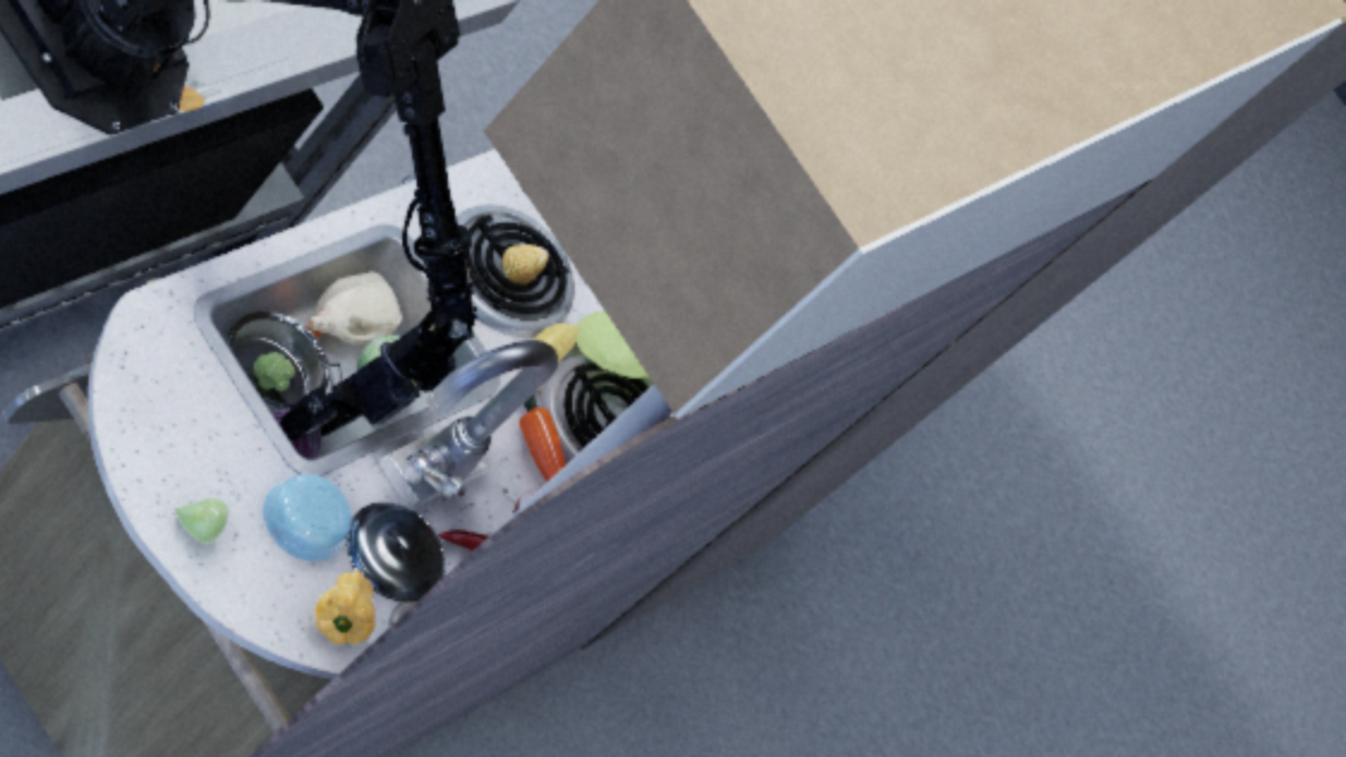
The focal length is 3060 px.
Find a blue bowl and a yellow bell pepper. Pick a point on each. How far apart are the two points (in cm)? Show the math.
Blue bowl: pixel (300, 523), depth: about 255.6 cm
Yellow bell pepper: pixel (358, 621), depth: about 252.0 cm
Gap across the image: about 9.4 cm
Depth gap = 255.6 - 252.0 = 3.6 cm
Total distance = sqrt(gap across the image^2 + depth gap^2) = sqrt(9.4^2 + 3.6^2) = 10.1 cm
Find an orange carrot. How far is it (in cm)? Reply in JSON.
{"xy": [537, 427], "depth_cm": 273.6}
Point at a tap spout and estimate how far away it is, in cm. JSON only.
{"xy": [477, 427], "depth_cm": 261.2}
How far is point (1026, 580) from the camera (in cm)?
380.6
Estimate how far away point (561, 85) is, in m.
2.205
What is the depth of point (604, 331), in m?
2.863
